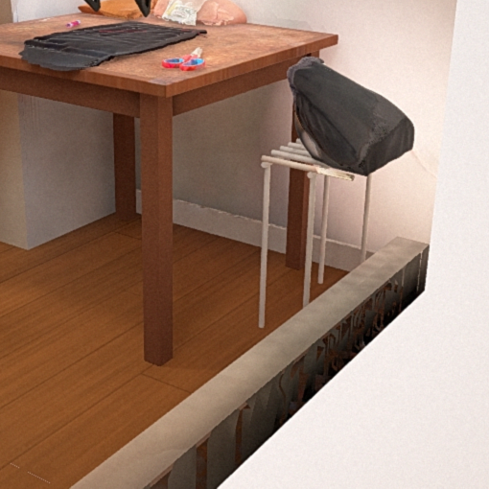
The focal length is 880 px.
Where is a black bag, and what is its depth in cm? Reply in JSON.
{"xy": [358, 144], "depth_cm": 164.2}
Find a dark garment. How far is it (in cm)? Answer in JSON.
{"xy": [53, 48], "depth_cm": 172.7}
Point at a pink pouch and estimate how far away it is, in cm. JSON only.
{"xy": [210, 12], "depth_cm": 206.0}
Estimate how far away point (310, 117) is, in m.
1.692
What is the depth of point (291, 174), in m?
2.097
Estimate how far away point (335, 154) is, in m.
1.669
